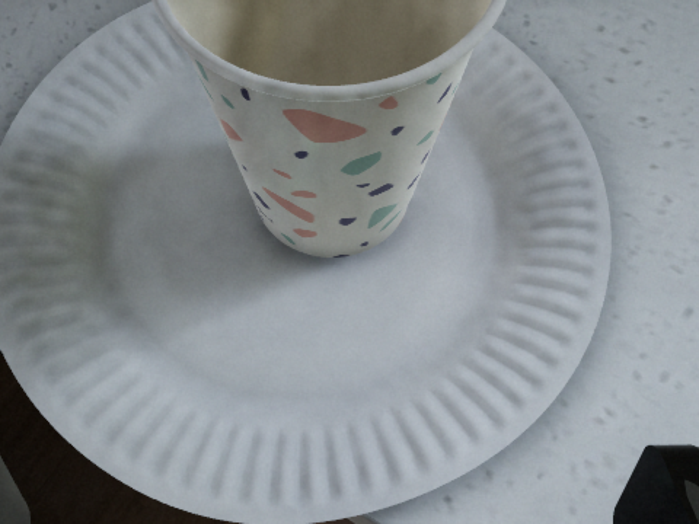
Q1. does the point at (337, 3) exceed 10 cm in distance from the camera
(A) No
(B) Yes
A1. B

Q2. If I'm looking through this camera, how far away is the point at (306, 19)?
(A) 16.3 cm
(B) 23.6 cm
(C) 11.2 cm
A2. B

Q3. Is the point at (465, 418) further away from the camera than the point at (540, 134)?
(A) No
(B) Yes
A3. A

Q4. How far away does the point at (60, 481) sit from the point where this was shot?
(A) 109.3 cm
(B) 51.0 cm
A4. A

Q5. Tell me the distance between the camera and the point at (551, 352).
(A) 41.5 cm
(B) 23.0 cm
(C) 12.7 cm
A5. B

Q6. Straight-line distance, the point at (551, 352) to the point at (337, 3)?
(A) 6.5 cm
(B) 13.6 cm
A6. B

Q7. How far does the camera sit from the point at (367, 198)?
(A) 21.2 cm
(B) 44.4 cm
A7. A

